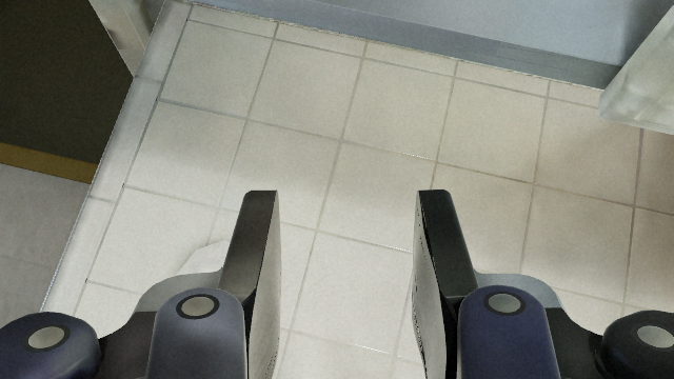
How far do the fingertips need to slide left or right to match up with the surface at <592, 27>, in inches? It comes to 3.9 inches right.
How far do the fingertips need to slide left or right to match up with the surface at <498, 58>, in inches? It comes to 2.6 inches right.
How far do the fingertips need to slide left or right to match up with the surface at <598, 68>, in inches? It comes to 4.0 inches right.
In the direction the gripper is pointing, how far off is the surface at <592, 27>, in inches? 5.9 inches more.
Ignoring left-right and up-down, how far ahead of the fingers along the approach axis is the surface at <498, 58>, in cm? Approx. 15.3 centimetres.
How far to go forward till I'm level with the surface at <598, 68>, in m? 0.142 metres along the approach axis.
